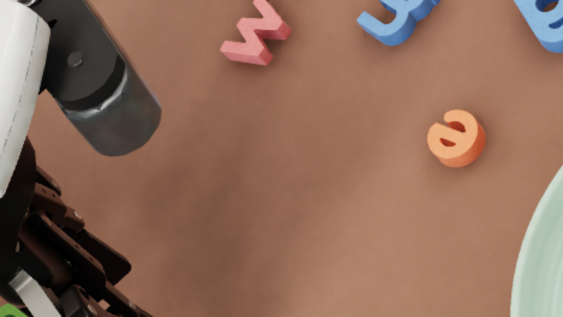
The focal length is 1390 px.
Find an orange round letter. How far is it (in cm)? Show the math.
Pixel: (448, 142)
Endpoints: (437, 157), (476, 121)
Apparent size = √((476 − 437)² + (157 − 121)²) = 53 px
Physical size ≈ 2.4 cm
Distance from the camera = focal length × physical size ÷ apparent size = 1390 × 2.4 ÷ 53 = 62.9 cm
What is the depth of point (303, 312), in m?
0.665
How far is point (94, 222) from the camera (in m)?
0.753
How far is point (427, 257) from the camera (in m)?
0.641
